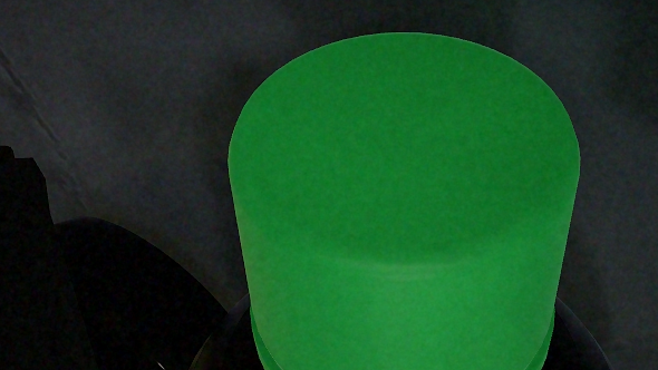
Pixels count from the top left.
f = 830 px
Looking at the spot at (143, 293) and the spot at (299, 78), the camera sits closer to the spot at (299, 78).
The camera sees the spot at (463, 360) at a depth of 0.07 meters.
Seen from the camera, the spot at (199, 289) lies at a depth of 0.18 meters.
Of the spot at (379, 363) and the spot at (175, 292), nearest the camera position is the spot at (379, 363).
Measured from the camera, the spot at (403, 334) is 0.06 meters away.
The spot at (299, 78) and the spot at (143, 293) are 0.12 meters apart.
